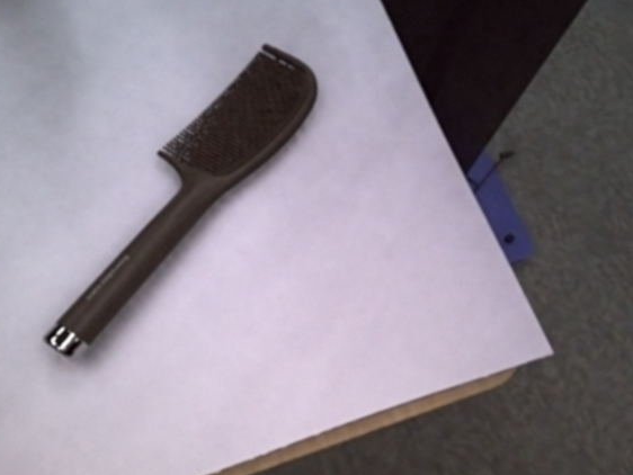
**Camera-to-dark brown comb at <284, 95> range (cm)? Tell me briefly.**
Roughly 33.4 cm.

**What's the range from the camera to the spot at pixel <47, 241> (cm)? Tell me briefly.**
Depth: 29.0 cm.

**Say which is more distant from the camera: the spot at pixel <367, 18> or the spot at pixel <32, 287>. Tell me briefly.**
Looks like the spot at pixel <367, 18>.

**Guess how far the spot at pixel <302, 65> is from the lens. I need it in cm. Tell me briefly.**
Estimated at 34.6 cm.

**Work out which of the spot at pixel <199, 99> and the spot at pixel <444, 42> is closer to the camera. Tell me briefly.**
The spot at pixel <199, 99> is closest.

